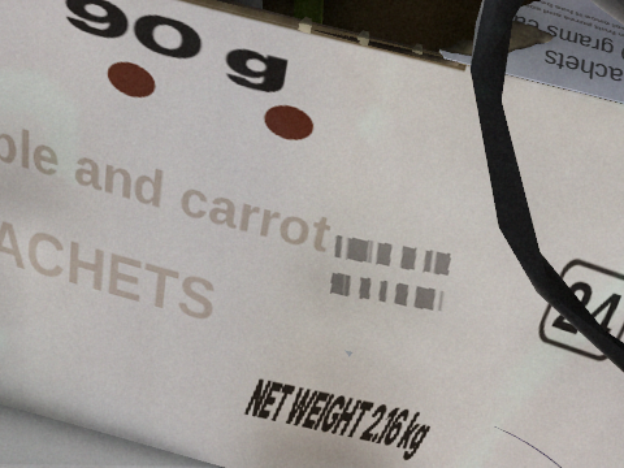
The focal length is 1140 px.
<question>closest to cam between pixel (450, 91) and pixel (163, 237)?</question>
<answer>Pixel (450, 91).</answer>
<question>Pixel (581, 308) — depth?</question>
<answer>15.8 cm.</answer>
<question>is pixel (355, 259) nearer to camera compared to pixel (252, 460)</question>
<answer>Yep.</answer>
